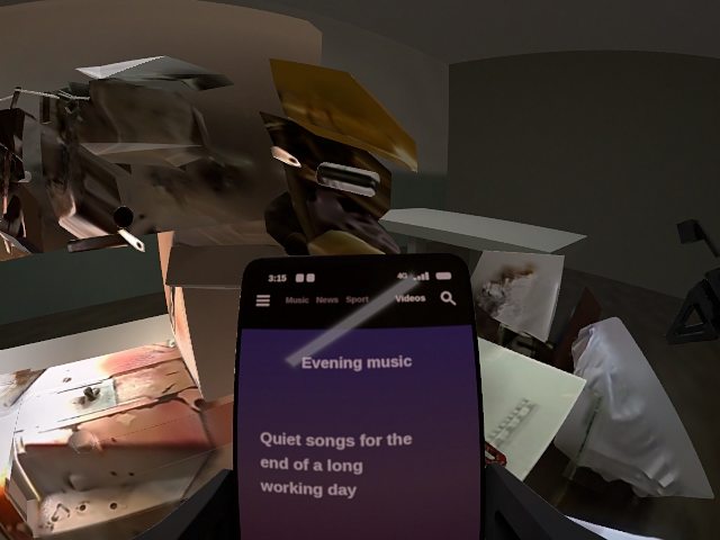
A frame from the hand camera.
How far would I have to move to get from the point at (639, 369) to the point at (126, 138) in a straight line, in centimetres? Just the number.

101

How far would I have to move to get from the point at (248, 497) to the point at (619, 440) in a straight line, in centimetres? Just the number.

103

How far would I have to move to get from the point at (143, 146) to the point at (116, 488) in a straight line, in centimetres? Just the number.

20

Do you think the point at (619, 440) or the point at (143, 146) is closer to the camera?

point at (143, 146)

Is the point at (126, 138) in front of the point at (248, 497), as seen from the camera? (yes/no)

no

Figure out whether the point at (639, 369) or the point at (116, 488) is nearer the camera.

point at (116, 488)

